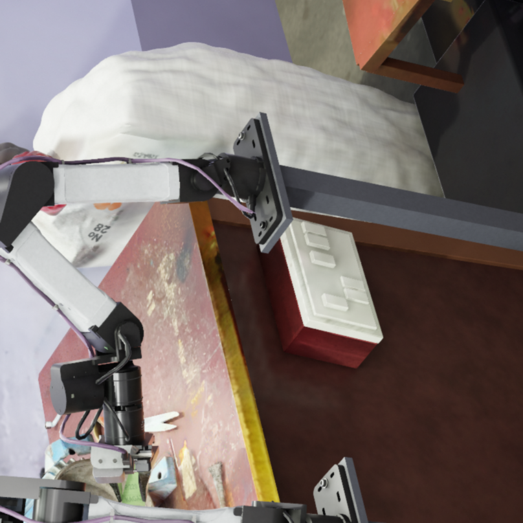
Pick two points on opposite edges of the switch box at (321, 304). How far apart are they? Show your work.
True size ≈ 24.8 cm
Endpoints: (295, 218), (339, 364)
Size in the image = √((339 − 295)² + (364 − 218)²) = 152 px
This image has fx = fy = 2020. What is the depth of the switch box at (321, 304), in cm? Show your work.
Depth = focal length × true size / size in the image = 2020 × 24.8 / 152 = 329.6 cm
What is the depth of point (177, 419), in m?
3.111
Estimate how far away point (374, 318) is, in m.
3.206
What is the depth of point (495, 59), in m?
4.216
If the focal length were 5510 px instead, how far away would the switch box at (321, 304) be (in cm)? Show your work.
Depth = focal length × true size / size in the image = 5510 × 24.8 / 152 = 899.0 cm
